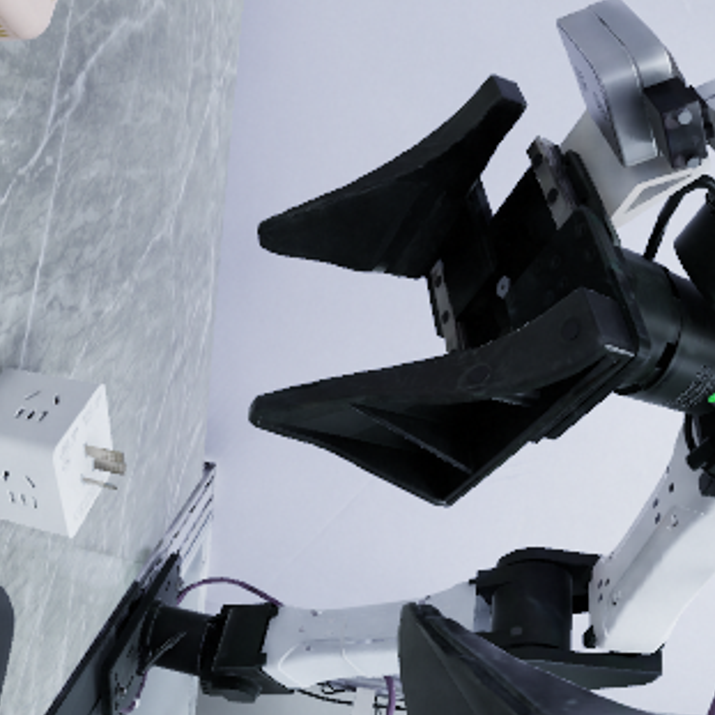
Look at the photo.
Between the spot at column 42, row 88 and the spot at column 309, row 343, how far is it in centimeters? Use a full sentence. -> The spot at column 309, row 343 and the spot at column 42, row 88 are 54.7 centimeters apart.
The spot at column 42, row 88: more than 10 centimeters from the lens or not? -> Yep.
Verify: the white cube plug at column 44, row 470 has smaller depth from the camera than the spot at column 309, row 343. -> Yep.
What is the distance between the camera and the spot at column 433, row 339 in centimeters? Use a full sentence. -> The photo places the spot at column 433, row 339 at a depth of 83.1 centimeters.
